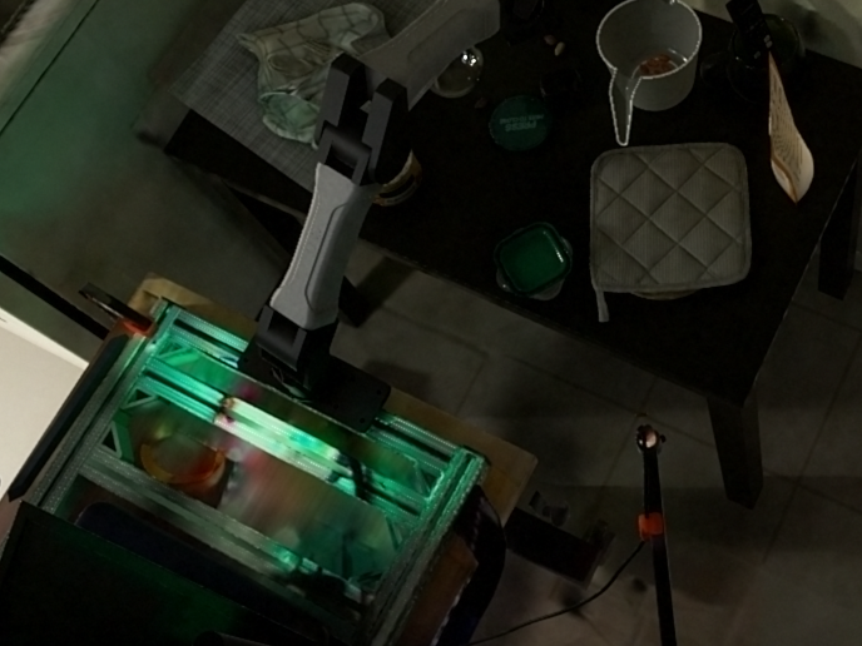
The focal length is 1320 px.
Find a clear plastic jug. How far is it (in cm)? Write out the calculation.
Location: (632, 30)
Endpoints: (611, 74), (697, 56)
Span in the image = √((697 − 611)² + (74 − 56)²) = 88 px
Actual span ≈ 11.5 cm
Distance from the camera = focal length × actual span ÷ span in the image = 1320 × 11.5 ÷ 88 = 172.5 cm
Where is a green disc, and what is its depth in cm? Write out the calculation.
Location: (525, 123)
Endpoints: (490, 123), (553, 123)
Span in the image = 553 − 490 = 63 px
Actual span ≈ 8.9 cm
Distance from the camera = focal length × actual span ÷ span in the image = 1320 × 8.9 ÷ 63 = 186.5 cm
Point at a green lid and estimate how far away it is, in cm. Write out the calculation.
Location: (533, 254)
Endpoints: (502, 276), (563, 242)
Span in the image = √((563 − 502)² + (276 − 242)²) = 70 px
Actual span ≈ 9.0 cm
Distance from the camera = focal length × actual span ÷ span in the image = 1320 × 9.0 ÷ 70 = 169.7 cm
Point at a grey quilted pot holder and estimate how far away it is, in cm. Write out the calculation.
Location: (645, 244)
Endpoints: (590, 236), (750, 225)
Span in the image = √((750 − 590)² + (236 − 225)²) = 160 px
Actual span ≈ 21.0 cm
Distance from the camera = focal length × actual span ÷ span in the image = 1320 × 21.0 ÷ 160 = 173.2 cm
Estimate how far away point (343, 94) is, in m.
1.442
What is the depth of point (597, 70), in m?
1.853
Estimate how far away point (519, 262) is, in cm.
171.2
